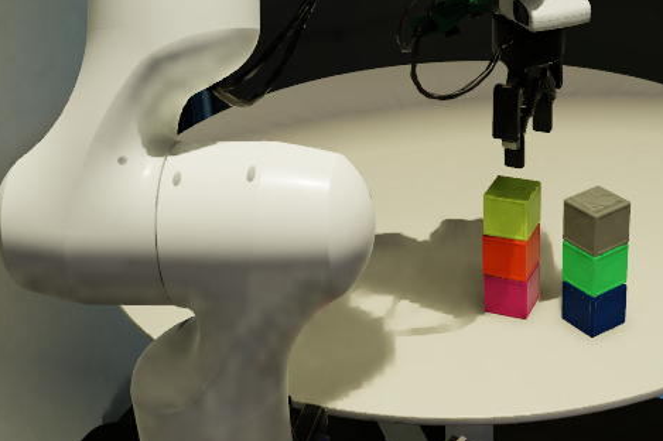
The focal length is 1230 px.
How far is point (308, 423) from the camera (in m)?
1.258
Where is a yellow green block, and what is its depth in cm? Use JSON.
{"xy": [518, 207], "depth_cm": 137.2}
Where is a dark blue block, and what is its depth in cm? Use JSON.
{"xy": [585, 317], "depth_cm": 139.2}
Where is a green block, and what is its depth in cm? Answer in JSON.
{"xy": [597, 272], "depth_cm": 135.9}
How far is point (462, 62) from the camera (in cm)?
215.1
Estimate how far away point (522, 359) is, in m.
1.372
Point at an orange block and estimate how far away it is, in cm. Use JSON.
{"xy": [511, 252], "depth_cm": 140.2}
